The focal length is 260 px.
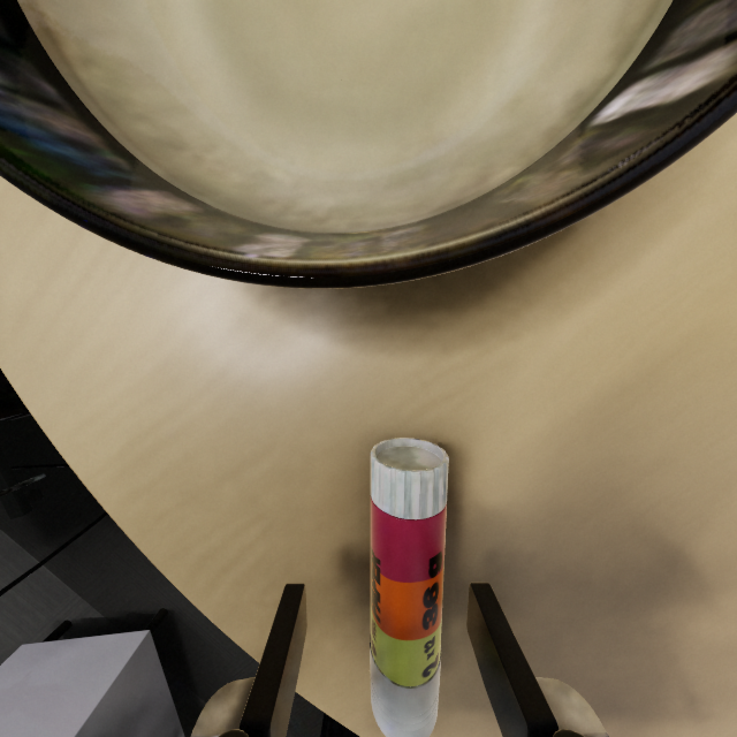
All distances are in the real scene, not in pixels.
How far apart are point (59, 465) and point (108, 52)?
1.366 m

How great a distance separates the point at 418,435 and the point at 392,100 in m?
0.119

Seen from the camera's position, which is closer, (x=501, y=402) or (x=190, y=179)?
(x=190, y=179)

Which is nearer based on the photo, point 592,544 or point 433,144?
point 433,144

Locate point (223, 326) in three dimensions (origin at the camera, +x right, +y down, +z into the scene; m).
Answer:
(-0.060, -0.017, 0.109)

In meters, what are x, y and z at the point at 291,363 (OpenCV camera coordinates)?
(-0.032, -0.002, 0.111)

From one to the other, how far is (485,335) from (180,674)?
173.8 cm

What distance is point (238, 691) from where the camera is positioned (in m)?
0.070

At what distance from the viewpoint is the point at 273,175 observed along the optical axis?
0.276 feet

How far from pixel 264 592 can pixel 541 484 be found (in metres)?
0.139

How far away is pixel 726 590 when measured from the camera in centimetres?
12.0

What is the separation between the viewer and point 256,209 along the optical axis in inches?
2.90

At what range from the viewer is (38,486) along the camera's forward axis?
94.1 cm

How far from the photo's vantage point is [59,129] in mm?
58

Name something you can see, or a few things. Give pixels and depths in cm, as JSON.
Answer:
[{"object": "glue stick", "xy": [417, 502], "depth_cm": 8.6}]

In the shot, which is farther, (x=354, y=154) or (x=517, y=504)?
(x=517, y=504)

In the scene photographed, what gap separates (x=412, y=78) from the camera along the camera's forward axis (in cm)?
8.3

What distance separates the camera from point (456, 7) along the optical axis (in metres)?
0.080
